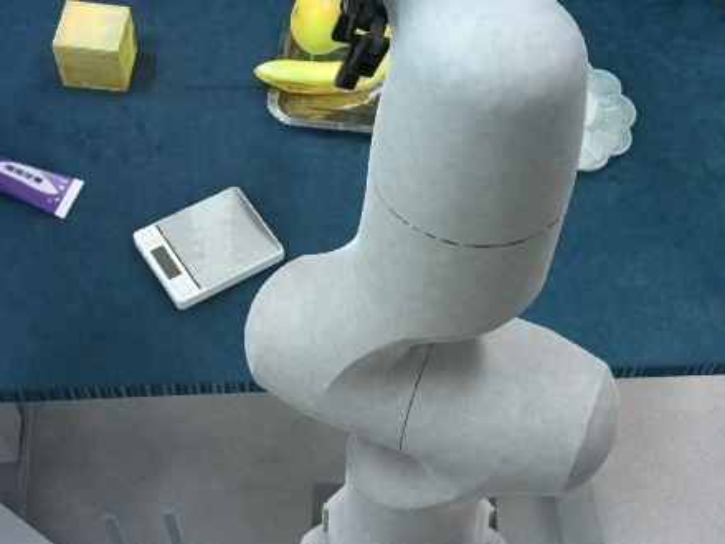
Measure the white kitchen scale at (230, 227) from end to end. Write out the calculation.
True span ≈ 12.4 cm
Edges: (155, 273), (261, 220)
Span in the image = sqrt((261 - 155)^2 + (273 - 220)^2) = 119 px
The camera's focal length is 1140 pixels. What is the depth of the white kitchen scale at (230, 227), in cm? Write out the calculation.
Depth = focal length * true span / span in the image = 1140 * 12.4 / 119 = 118.8 cm
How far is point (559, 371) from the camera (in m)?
0.71
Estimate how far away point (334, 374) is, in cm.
70.1
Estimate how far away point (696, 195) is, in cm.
132.8
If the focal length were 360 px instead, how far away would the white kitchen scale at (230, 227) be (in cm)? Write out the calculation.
Depth = focal length * true span / span in the image = 360 * 12.4 / 119 = 37.5 cm
